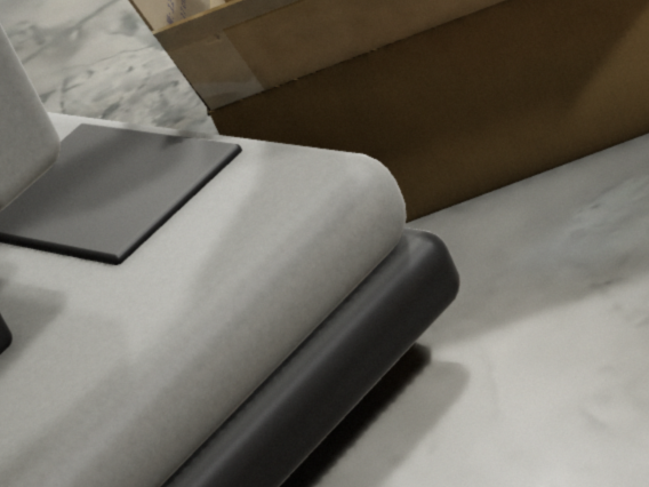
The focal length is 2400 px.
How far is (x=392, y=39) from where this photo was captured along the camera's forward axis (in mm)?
2009

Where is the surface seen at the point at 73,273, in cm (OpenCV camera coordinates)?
(-19.0, 2.3, 182.9)

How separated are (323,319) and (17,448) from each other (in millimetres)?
267

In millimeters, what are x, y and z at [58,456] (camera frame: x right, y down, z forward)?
(-181, 145, 1641)

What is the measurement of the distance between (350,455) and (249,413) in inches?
5.60

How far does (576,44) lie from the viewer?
2023 millimetres

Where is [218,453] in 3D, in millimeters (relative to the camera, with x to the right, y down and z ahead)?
(-76, 150, 1723)

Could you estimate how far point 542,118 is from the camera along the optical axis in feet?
6.752

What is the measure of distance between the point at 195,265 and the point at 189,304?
4.9 centimetres

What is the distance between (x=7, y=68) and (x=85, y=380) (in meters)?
0.234

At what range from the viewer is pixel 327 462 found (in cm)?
186.4

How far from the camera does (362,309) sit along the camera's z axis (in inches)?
71.13

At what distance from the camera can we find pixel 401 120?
205.2cm

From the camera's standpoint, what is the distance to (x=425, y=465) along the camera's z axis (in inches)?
71.34

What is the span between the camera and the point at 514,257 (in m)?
1.996

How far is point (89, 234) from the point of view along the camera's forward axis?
6.084ft

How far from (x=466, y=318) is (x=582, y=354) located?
13.3 cm
